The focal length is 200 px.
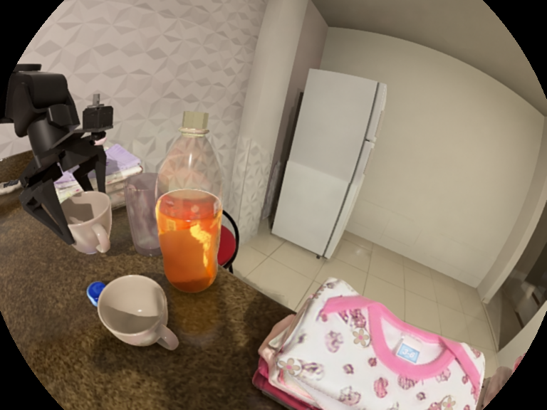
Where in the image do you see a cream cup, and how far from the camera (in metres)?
(81, 208), 0.189 metres

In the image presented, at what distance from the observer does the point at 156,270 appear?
0.876 feet

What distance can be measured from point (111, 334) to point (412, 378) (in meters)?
0.308

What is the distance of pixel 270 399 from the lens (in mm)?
141

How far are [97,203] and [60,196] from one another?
19.0 cm

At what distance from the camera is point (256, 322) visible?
0.769ft

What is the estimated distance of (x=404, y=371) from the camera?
0.095m

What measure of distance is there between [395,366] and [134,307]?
28.3cm

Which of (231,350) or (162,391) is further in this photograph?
(231,350)

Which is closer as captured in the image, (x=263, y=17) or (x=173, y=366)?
(x=173, y=366)

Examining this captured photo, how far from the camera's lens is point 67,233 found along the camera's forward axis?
5.24 inches

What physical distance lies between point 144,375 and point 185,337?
0.073 m

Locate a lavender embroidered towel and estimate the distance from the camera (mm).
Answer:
(124, 159), 396 mm

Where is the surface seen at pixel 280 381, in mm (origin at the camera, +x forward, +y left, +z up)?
(125, -6, -149)

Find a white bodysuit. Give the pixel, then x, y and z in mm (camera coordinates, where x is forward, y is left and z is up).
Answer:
(341, 359), at (109, -49, -111)

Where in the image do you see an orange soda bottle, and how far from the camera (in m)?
(182,201), 0.181 m

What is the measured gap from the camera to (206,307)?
23.7 cm

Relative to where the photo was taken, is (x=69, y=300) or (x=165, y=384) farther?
(x=69, y=300)

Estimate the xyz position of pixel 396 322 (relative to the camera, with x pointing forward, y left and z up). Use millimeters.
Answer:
(135, -109, -105)

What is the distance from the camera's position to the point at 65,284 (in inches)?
6.69

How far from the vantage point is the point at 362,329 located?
0.130m
